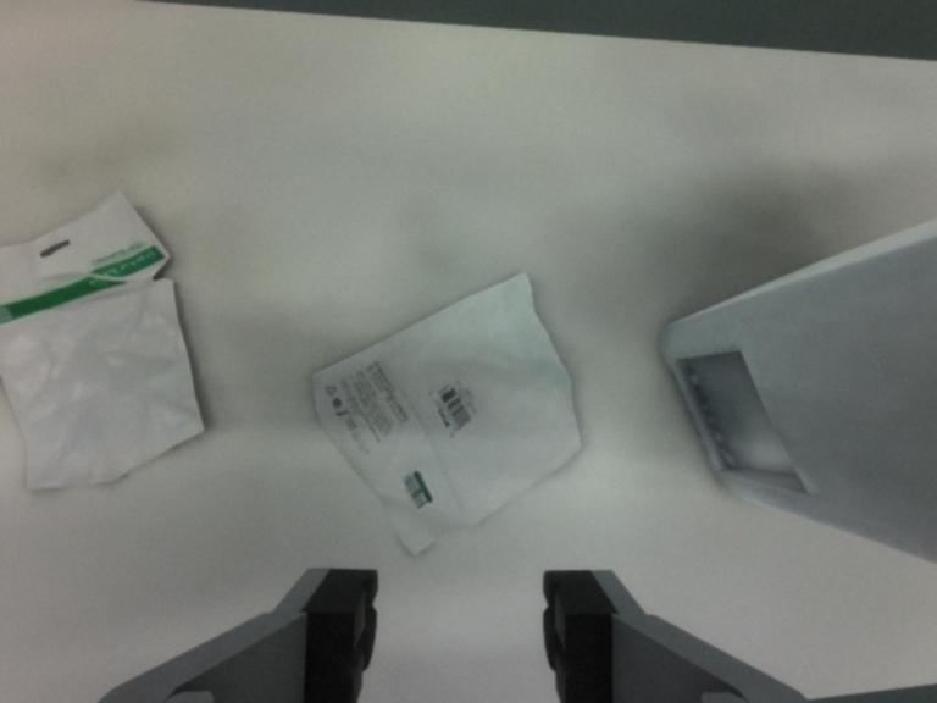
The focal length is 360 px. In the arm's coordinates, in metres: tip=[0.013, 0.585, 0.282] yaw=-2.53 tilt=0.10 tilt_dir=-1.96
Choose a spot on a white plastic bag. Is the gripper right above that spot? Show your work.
White plastic bag: pixel (465, 413)
Going straight down, the gripper lands at: (441, 452)
Gap right in the image ≈ 0.018 m
Gap up in the image ≈ 0.030 m
Image right, in the arm's axes = (cos(yaw), sin(yaw)) = (cos(-2.53), sin(-2.53)) = (-0.819, -0.574)
Image up, in the arm's axes = (-sin(yaw), cos(yaw)) = (0.574, -0.819)
Move = gap right * image right + gap up * image up = 0.018 * (-0.819, -0.574) + 0.030 * (0.574, -0.819) = (0.002, -0.035) m
Goal = tip + move = (0.013, 0.585) + (0.002, -0.035) = (0.015, 0.550) m
Length of the move = sqrt(0.002^2 + (-0.035)^2) = 0.035 m
Lined up (within 0.02 m)? 0.035 >= 0.02, so no
